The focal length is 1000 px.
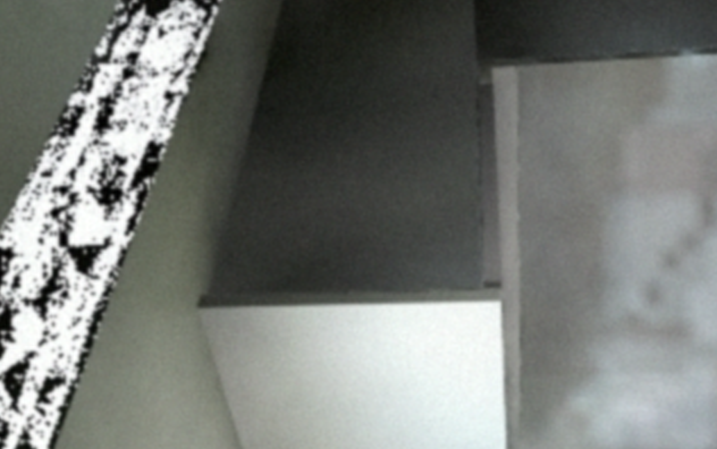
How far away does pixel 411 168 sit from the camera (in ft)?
3.914

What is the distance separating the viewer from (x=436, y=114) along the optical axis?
1.270 meters

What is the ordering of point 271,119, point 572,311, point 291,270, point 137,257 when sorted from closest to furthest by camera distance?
point 137,257, point 291,270, point 271,119, point 572,311

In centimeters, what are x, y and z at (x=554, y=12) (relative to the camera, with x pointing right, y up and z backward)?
(28.0, 30.2, -142.1)

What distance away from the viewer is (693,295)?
1.593 meters

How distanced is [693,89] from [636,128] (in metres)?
0.092

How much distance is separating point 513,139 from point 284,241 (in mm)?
443

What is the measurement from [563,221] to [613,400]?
443 mm

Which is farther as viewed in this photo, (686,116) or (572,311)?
(572,311)

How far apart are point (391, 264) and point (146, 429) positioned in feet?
1.054

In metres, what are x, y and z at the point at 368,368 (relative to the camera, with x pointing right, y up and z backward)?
(0.011, -0.160, -1.107)

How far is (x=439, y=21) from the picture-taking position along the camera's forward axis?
143.9 centimetres

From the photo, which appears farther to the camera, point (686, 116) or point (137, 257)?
point (686, 116)

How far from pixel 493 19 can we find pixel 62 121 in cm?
66.4

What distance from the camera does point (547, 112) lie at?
4.522 ft

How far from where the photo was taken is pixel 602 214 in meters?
1.494

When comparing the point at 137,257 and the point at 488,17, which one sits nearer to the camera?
the point at 137,257

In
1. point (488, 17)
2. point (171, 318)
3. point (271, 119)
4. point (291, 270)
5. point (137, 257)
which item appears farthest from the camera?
point (488, 17)

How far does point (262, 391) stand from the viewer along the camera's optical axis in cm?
114.8

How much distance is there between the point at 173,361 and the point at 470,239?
0.346 metres

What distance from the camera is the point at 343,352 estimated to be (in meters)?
1.092

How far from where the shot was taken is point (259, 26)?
1391 mm

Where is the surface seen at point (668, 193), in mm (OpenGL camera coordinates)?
(453, 45, -1459)
